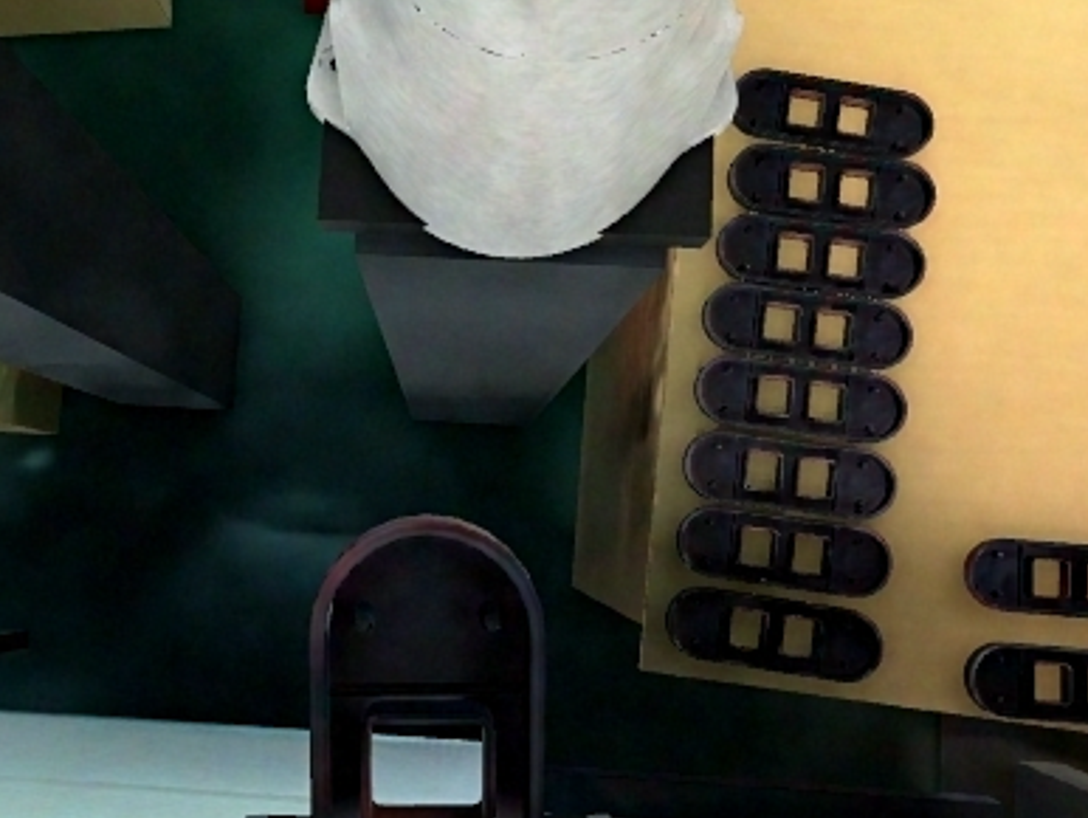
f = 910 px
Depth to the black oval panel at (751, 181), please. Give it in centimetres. About 63.8cm from the camera.
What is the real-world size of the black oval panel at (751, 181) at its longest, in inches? I'd put the black oval panel at (751, 181) at 5.6in.
